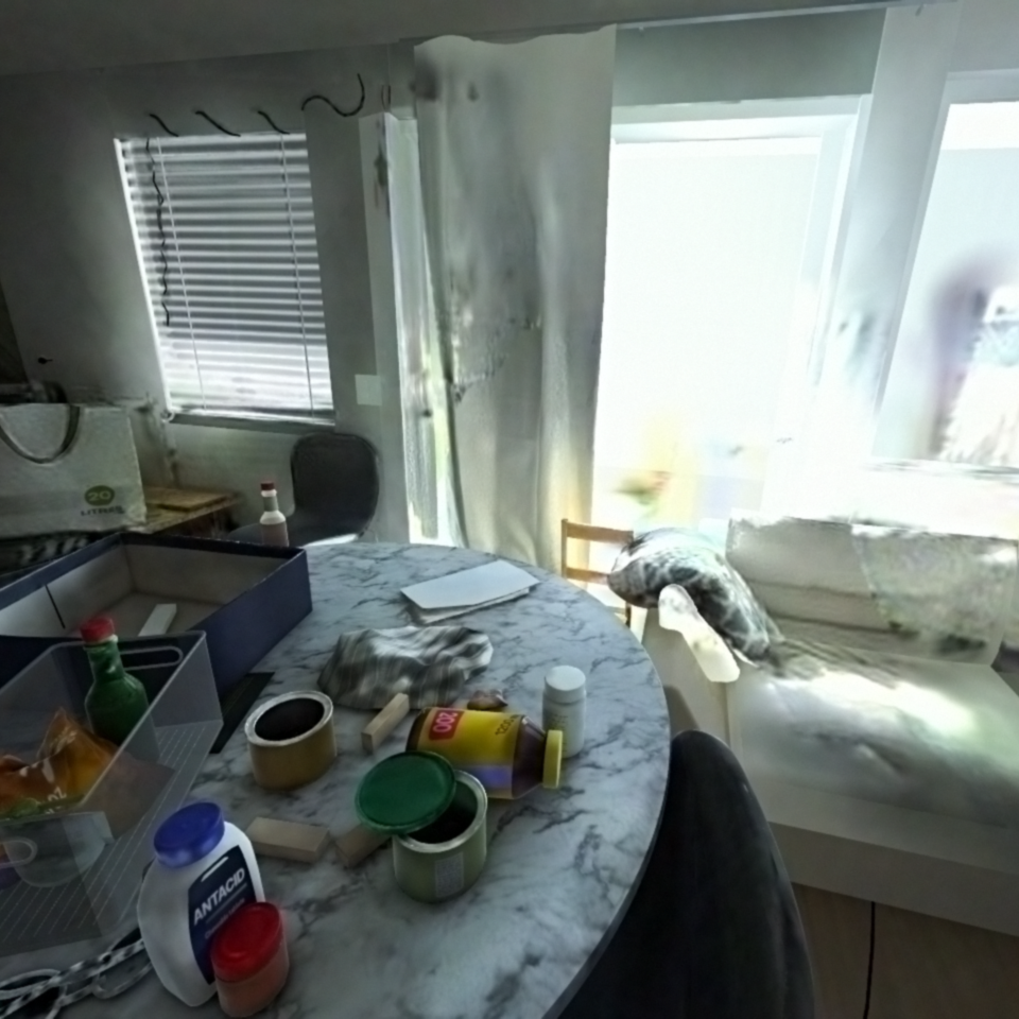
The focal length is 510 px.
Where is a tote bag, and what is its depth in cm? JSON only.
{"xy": [13, 490], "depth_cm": 169.3}
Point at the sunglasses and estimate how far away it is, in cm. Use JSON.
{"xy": [13, 994], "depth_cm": 35.5}
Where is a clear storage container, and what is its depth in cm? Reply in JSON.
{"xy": [93, 888], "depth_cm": 39.7}
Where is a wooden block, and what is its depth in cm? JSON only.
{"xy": [290, 839], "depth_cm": 47.9}
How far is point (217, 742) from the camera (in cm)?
60.5
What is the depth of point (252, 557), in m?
0.86
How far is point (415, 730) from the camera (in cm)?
53.5
